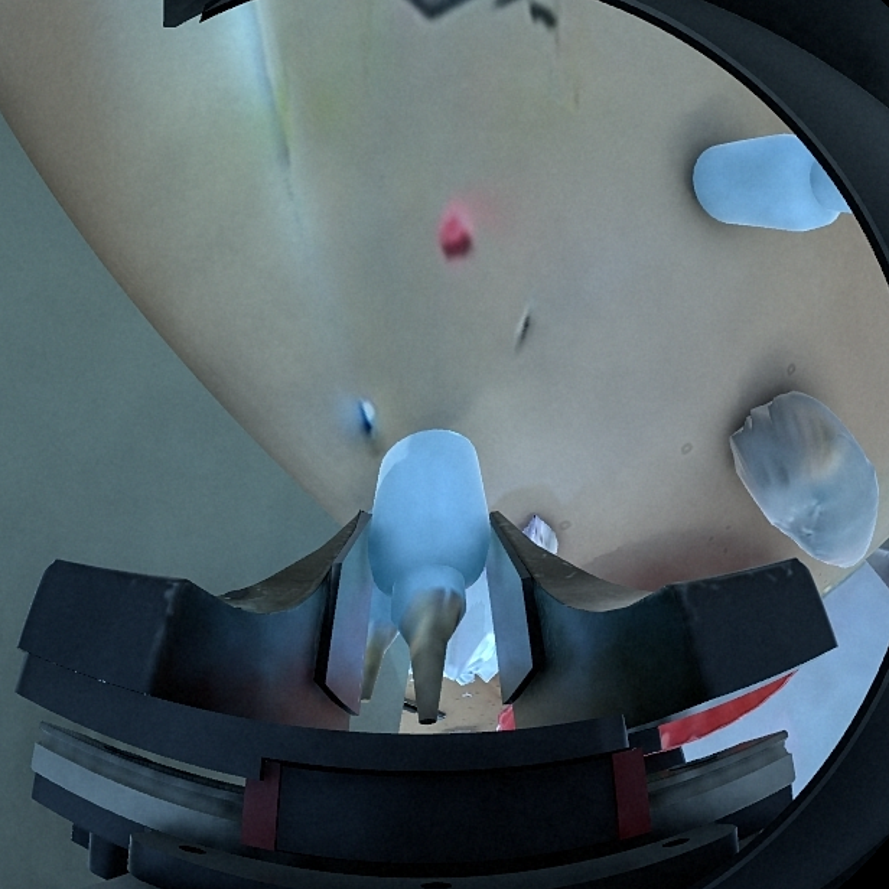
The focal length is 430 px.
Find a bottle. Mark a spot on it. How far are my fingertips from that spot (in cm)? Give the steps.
Where the fingertips would meet: pixel (427, 510), depth ≈ 14.2 cm
Bottle: pixel (417, 567), depth ≈ 11.2 cm
Ahead = object depth - fingertip depth = 11.2 - 14.2 = -3.0 cm
Right of the fingertips ≈ -0.3 cm
Down from the fingertips ≈ 1.0 cm
Straight-line distance = √(ahead² + right² + down²) = √((-3.0)² + (-0.3)² + 1.0²) = 3.2 cm
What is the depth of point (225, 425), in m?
0.205
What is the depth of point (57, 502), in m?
0.112
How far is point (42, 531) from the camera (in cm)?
10.2
